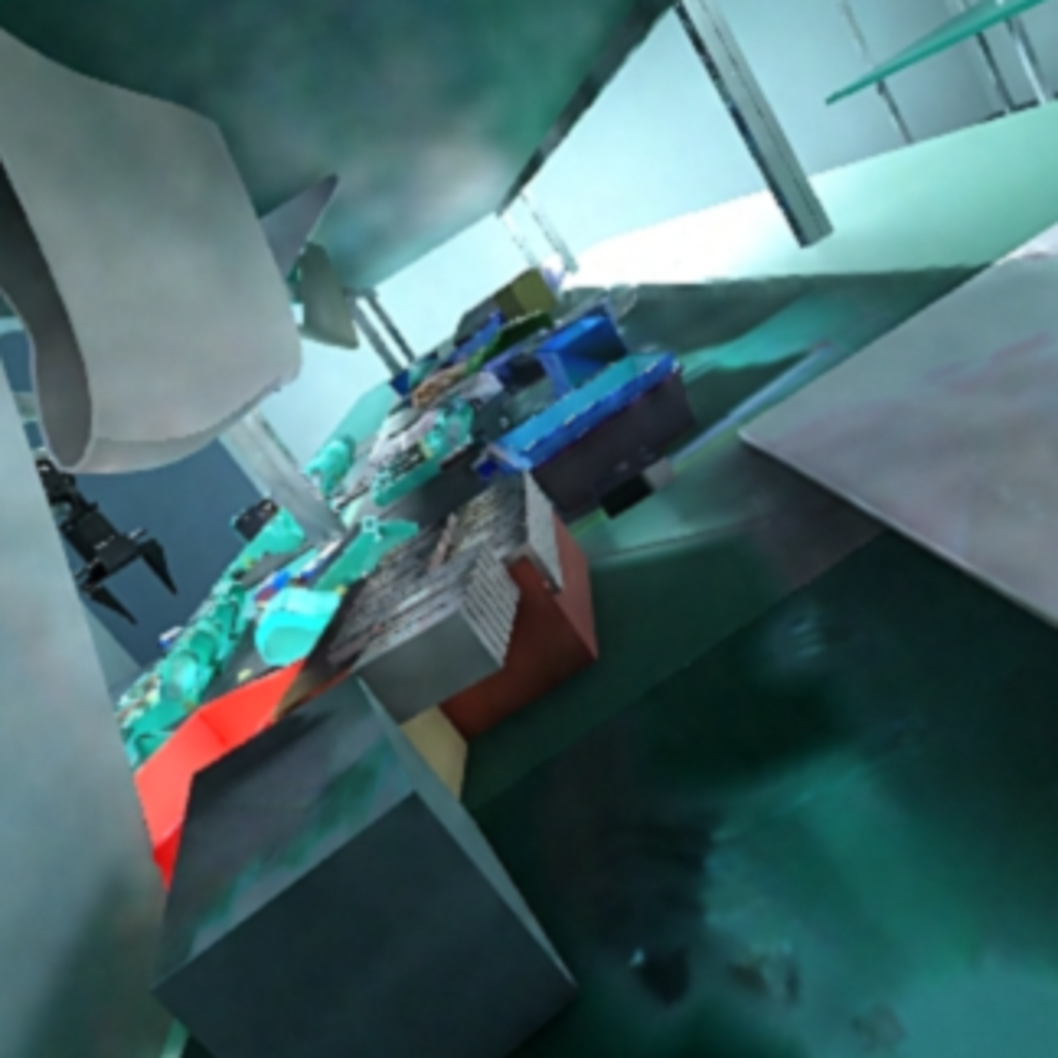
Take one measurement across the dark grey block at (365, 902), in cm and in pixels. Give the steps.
Actual size ≈ 11.8 cm
Endpoints: (199, 1041), (469, 816)
Size in pixels = √((469 − 199)² + (1041 − 816)²) = 351 px
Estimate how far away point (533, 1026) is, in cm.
30.7
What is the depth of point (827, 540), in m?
0.499
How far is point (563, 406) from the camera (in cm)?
88.9
